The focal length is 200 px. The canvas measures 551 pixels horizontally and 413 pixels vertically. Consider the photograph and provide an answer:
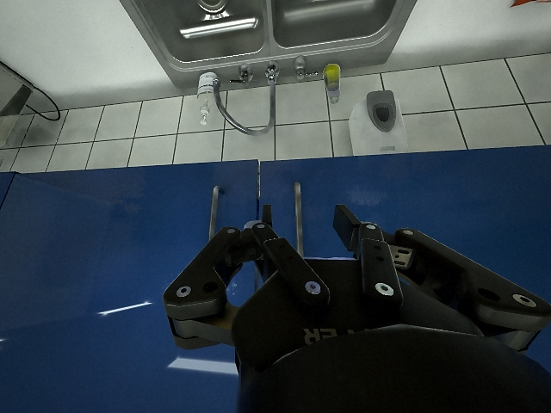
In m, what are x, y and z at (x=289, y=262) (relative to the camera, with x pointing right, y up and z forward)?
(0.005, -0.024, 0.085)

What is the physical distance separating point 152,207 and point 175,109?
73.0 cm

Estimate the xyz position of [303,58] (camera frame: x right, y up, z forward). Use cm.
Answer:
(8.8, 52.1, 70.5)

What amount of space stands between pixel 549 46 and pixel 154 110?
1.458 m

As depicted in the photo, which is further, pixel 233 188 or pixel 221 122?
pixel 221 122

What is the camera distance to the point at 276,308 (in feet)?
0.233

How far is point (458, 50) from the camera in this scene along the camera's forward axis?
740mm

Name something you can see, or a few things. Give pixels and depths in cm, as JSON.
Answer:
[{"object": "faucet spout", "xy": [229, 119], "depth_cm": 55.6}, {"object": "yellow dish soap bottle", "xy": [333, 81], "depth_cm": 72.4}, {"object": "dispenser", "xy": [386, 102], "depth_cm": 62.3}]

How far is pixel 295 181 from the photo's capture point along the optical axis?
28.2cm

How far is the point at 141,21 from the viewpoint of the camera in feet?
1.863

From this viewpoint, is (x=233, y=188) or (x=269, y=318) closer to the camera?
(x=269, y=318)

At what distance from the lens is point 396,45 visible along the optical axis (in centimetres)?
70.6

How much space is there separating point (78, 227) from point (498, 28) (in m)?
1.223

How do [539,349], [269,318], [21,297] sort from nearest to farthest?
1. [269,318]
2. [539,349]
3. [21,297]

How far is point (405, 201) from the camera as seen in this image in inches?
10.44

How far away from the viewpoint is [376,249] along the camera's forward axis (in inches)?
3.78

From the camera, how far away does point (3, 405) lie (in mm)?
213

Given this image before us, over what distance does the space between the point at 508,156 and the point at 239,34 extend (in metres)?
0.837
